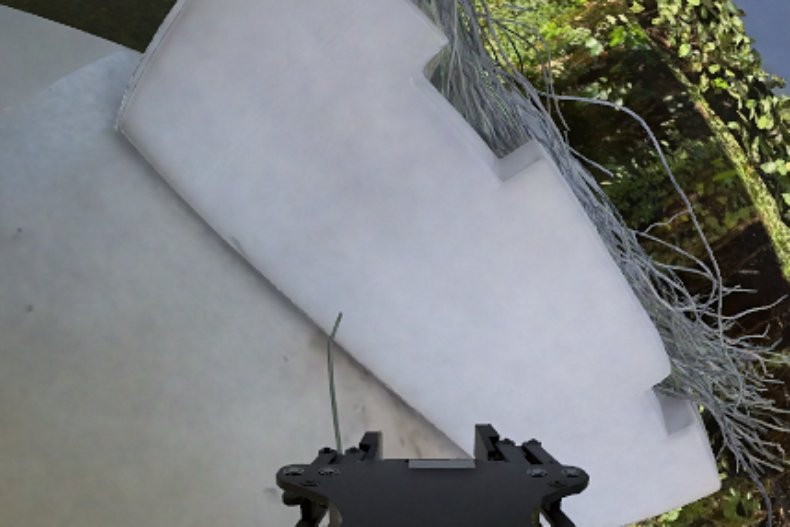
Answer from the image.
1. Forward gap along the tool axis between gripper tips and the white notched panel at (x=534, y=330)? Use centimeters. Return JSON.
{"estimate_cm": 11.0}
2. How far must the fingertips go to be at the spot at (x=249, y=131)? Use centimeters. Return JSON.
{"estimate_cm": 20.7}
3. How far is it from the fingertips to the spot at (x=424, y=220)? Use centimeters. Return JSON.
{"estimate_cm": 13.5}
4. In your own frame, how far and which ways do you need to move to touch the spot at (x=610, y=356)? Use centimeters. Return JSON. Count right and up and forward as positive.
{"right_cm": 13.8, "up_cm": 2.4, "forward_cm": 11.5}
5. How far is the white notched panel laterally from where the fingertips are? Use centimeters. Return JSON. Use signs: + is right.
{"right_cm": 7.7}
